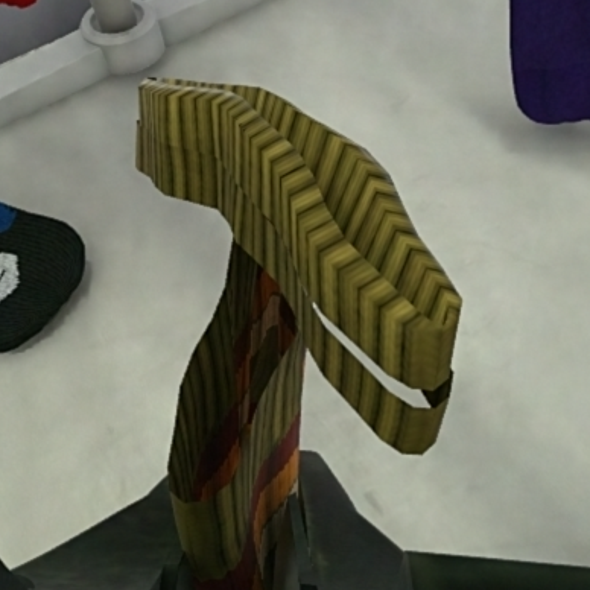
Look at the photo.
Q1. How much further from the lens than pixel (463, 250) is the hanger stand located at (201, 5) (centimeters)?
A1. The hanger stand located at (201, 5) is farther by 12.3 cm.

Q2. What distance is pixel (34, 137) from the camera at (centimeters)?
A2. The depth is 50.7 cm.

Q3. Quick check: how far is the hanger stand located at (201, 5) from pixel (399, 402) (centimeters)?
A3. Around 51.6 cm.

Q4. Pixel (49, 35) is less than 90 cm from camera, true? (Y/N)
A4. Y.

